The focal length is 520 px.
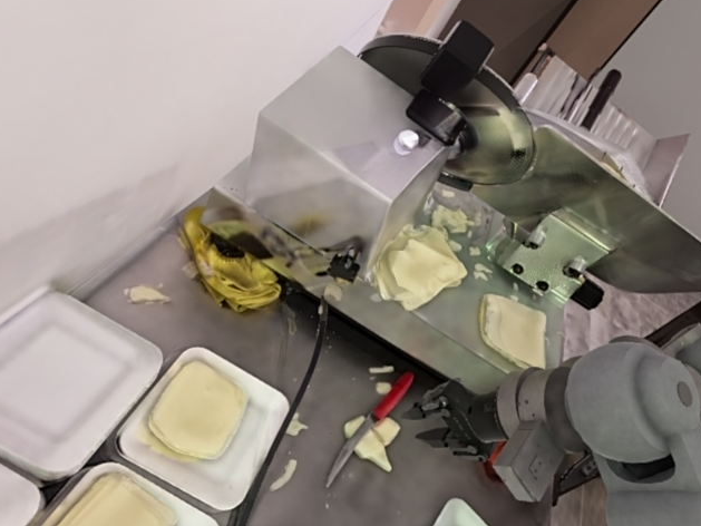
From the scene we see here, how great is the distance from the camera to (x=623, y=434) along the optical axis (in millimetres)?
377

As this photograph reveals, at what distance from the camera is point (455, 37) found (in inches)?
20.68

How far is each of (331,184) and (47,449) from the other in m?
0.376

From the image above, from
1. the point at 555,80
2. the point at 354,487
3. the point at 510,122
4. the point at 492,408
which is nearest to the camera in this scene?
the point at 492,408

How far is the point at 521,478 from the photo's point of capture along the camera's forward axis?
1.388ft

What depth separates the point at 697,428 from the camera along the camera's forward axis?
14.82 inches

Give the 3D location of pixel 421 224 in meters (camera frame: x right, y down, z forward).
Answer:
(0.116, -0.064, 0.809)

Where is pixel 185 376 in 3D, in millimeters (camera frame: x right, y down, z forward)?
(-182, 125, 635)

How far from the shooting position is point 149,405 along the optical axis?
0.610m

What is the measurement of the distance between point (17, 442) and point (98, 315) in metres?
0.143

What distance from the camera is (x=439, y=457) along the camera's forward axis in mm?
735

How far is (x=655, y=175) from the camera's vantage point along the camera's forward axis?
805mm

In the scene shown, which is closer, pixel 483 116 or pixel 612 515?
pixel 612 515

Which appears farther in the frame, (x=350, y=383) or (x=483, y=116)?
(x=350, y=383)

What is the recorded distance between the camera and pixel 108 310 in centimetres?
67.2

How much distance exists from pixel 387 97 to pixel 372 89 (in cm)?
2.0

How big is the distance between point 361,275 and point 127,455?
1.036 ft
